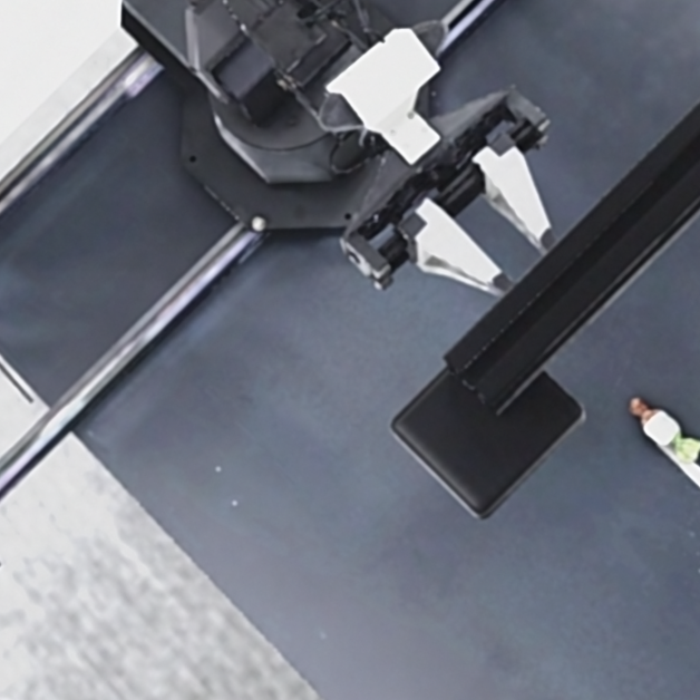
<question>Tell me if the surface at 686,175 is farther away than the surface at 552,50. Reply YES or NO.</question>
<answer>NO</answer>
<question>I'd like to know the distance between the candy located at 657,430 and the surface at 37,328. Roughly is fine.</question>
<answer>roughly 52 centimeters</answer>
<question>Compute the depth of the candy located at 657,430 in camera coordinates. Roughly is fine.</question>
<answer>roughly 132 centimeters</answer>
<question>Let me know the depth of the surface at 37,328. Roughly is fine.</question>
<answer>roughly 145 centimeters</answer>
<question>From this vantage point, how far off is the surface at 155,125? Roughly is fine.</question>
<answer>roughly 147 centimeters</answer>
